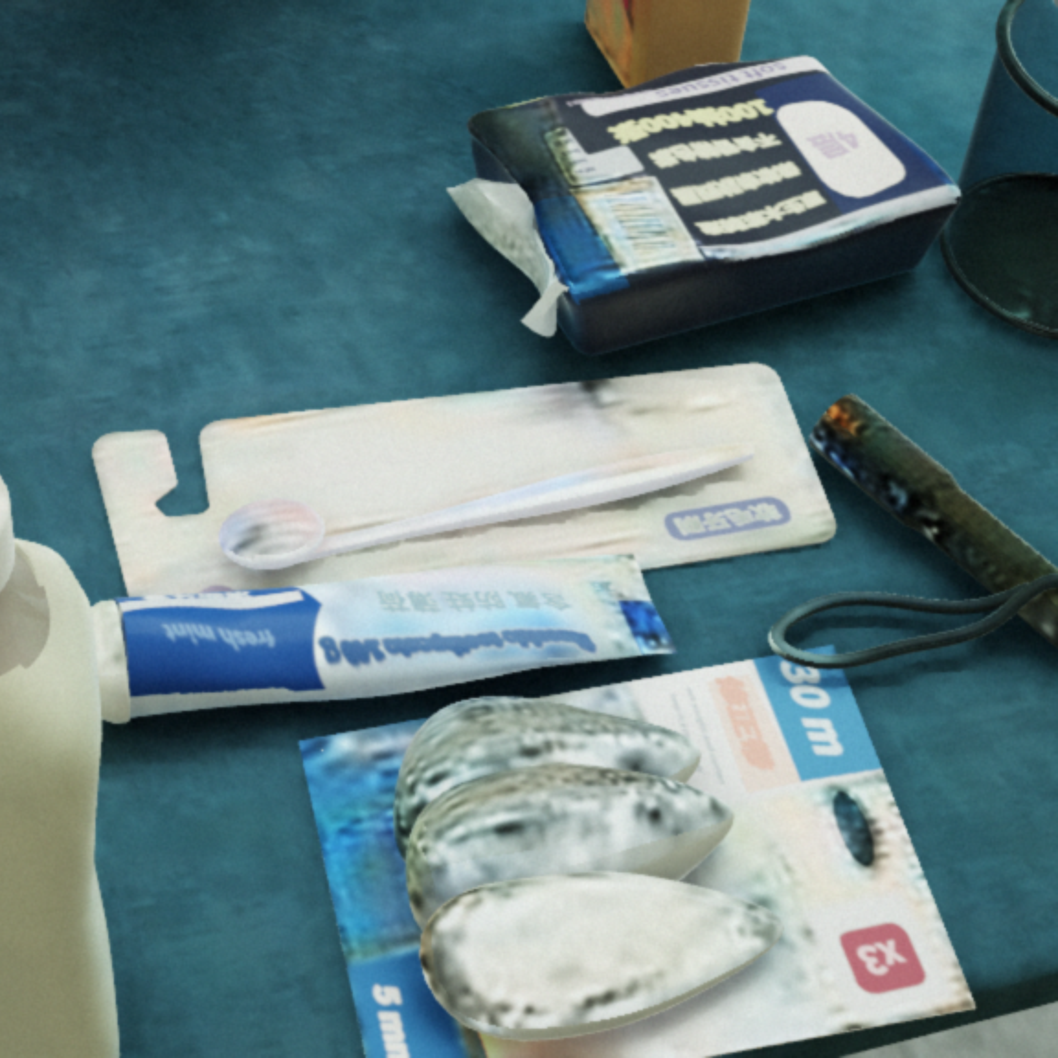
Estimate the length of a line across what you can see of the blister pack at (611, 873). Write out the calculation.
Real size ~ 17.2 cm
Edges: (337, 923), (903, 821)
Size in the image = sqrt((903 - 337)**2 + (923 - 821)**2) = 575 px
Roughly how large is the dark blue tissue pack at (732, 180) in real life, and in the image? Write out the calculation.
Real size ~ 15.2 cm
Edges: (492, 245), (905, 134)
Size in the image = sqrt((905 - 492)**2 + (245 - 134)**2) = 428 px
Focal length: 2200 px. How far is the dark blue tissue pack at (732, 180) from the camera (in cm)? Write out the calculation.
Distance from the camera = focal length * real size / size in the image = 2200 * 15.2 / 428 = 78.1 cm
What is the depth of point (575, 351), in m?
0.766
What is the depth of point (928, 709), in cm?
68.1
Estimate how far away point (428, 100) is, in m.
0.844
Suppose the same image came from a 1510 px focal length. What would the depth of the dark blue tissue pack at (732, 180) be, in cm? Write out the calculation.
Distance from the camera = focal length * real size / size in the image = 1510 * 15.2 / 428 = 53.6 cm
